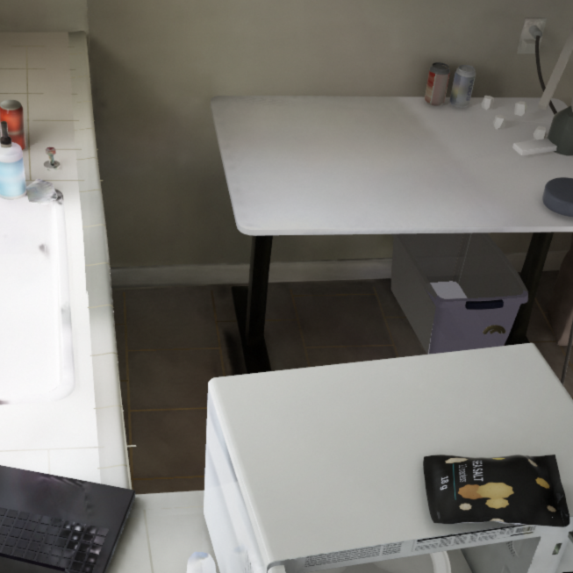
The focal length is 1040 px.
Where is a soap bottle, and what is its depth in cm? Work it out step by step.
Location: (7, 170)
Edge pixels: (3, 121), (12, 199)
Size in the image = √((12 - 3)² + (199 - 121)²) = 79 px
Real size ≈ 17.9 cm
Distance from the camera = focal length × real size / size in the image = 1040 × 17.9 / 79 = 235.6 cm
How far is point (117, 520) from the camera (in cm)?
168.8
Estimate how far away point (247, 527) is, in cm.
136.6
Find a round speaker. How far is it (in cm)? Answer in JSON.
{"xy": [567, 203], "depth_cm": 291.5}
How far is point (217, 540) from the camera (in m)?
1.615
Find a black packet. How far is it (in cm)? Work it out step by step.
Location: (513, 497)
Edge pixels: (425, 490), (564, 490)
Size in the image = 564 - 425 = 139 px
Real size ≈ 18.0 cm
Distance from the camera = focal length × real size / size in the image = 1040 × 18.0 / 139 = 134.7 cm
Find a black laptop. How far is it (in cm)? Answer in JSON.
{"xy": [38, 520], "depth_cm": 167.4}
